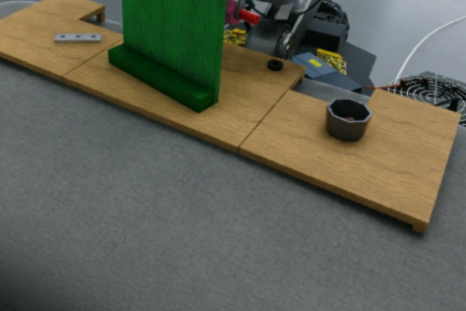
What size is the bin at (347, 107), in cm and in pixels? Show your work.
Real size ≈ 5.3 cm
Edges: (326, 111), (366, 127)
Apparent size = sqrt((366 - 326)^2 + (127 - 111)^2) = 43 px
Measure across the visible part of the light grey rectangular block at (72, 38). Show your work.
Real size ≈ 7.9 cm
Edges: (54, 38), (101, 38)
Apparent size = 101 - 54 = 47 px
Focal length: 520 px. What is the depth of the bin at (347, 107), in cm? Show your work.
Distance from the camera = focal length * real size / apparent size = 520 * 5.3 / 43 = 64.1 cm
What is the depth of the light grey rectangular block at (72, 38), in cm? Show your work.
Distance from the camera = focal length * real size / apparent size = 520 * 7.9 / 47 = 87.4 cm
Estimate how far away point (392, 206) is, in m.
0.59
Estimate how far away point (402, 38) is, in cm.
175.8
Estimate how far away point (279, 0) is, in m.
1.05
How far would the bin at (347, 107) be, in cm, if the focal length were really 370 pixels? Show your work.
Distance from the camera = focal length * real size / apparent size = 370 * 5.3 / 43 = 45.6 cm
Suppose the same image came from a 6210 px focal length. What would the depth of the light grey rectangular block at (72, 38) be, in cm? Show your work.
Distance from the camera = focal length * real size / apparent size = 6210 * 7.9 / 47 = 1043.8 cm
